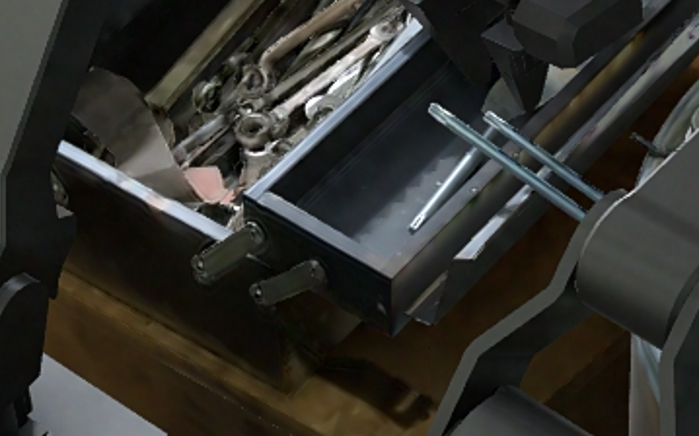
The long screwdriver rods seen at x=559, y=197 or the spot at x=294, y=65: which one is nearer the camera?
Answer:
the long screwdriver rods seen at x=559, y=197
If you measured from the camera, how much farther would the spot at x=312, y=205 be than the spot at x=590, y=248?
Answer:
0.73 m
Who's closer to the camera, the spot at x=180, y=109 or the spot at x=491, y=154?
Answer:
the spot at x=491, y=154
